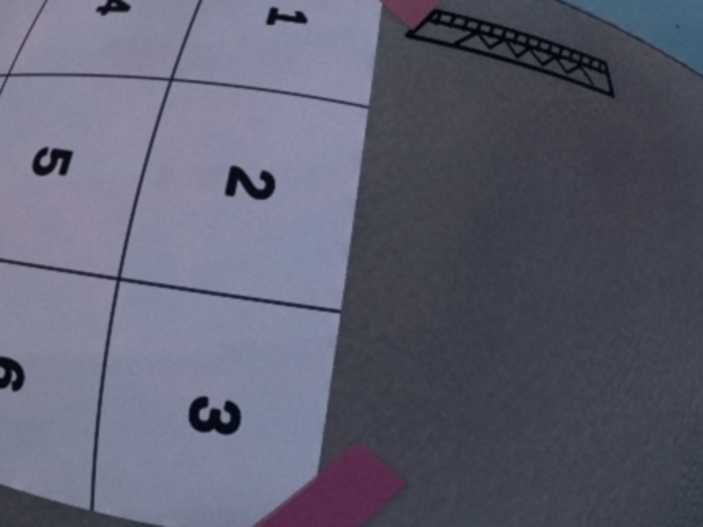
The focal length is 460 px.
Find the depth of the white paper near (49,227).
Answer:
10.3 centimeters.
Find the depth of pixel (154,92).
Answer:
11.7 centimeters.
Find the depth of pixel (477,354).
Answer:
11.8 centimeters.
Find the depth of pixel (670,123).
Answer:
15.7 centimeters.
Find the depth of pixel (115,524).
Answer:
9.1 centimeters.
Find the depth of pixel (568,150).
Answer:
13.9 centimeters.
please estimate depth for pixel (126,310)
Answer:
10.3 centimeters.
